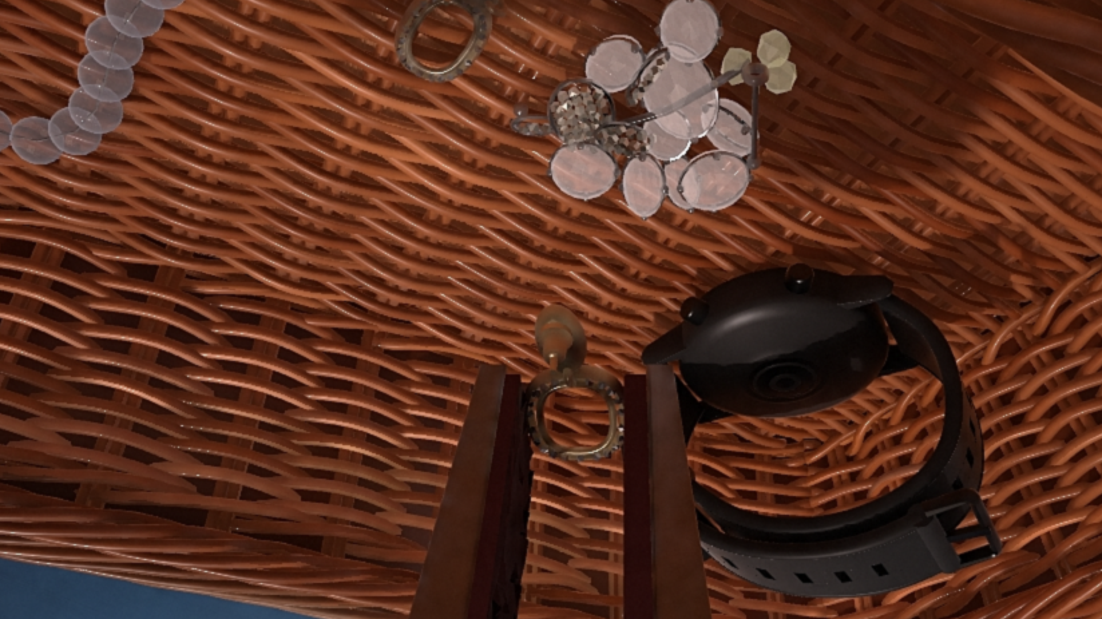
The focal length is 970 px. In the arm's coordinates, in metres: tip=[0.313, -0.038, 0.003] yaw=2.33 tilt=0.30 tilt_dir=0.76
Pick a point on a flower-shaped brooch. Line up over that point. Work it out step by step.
Flower-shaped brooch: at (643, 186)
Spot straight below the gripper: (585, 193)
Error right in the picture: about 0.010 m
Error up in the picture: about 0.002 m
Picture right, in the arm's axes = (cos(yaw), sin(yaw)) = (cos(2.33), sin(2.33)) = (-0.688, 0.725)
Picture up, in the arm's axes = (-sin(yaw), cos(yaw)) = (-0.725, -0.688)
Move = error right * picture right + error up * picture up = 0.010 * (-0.688, 0.725) + 0.002 * (-0.725, -0.688) = (-0.008, 0.006) m
Goal = tip + move = (0.313, -0.038) + (-0.008, 0.006) = (0.305, -0.032) m
Distance to move = sqrt((-0.008)^2 + 0.006^2) = 0.010 m
Lined up already (within 0.02 m)? 0.010 < 0.02, so yes
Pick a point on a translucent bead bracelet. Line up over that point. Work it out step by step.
Translucent bead bracelet: at (106, 67)
Spot straight below the gripper: (585, 193)
Error right in the picture: about -0.073 m
Error up in the picture: about 0.021 m
Picture right, in the arm's axes = (cos(yaw), sin(yaw)) = (cos(2.33), sin(2.33)) = (-0.688, 0.725)
Picture up, in the arm's axes = (-sin(yaw), cos(yaw)) = (-0.725, -0.688)
Move = error right * picture right + error up * picture up = -0.073 * (-0.688, 0.725) + 0.021 * (-0.725, -0.688) = (0.035, -0.067) m
Goal = tip + move = (0.313, -0.038) + (0.035, -0.067) = (0.348, -0.105) m
Distance to move = sqrt(0.035^2 + (-0.067)^2) = 0.076 m
Lined up already (within 0.02 m)? 0.076 >= 0.02, so no
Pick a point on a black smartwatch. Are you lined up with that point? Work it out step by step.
Black smartwatch: at (775, 345)
Spot straight below the gripper: (585, 193)
Error right in the picture: about 0.036 m
Error up in the picture: about -0.041 m
Picture right, in the arm's axes = (cos(yaw), sin(yaw)) = (cos(2.33), sin(2.33)) = (-0.688, 0.725)
Picture up, in the arm's axes = (-sin(yaw), cos(yaw)) = (-0.725, -0.688)
Move = error right * picture right + error up * picture up = 0.036 * (-0.688, 0.725) + (-0.041) * (-0.725, -0.688) = (0.005, 0.054) m
Goal = tip + move = (0.313, -0.038) + (0.005, 0.054) = (0.318, 0.016) m
Distance to move = sqrt(0.005^2 + 0.054^2) = 0.054 m
Lined up (within 0.02 m)? 0.054 >= 0.02, so no
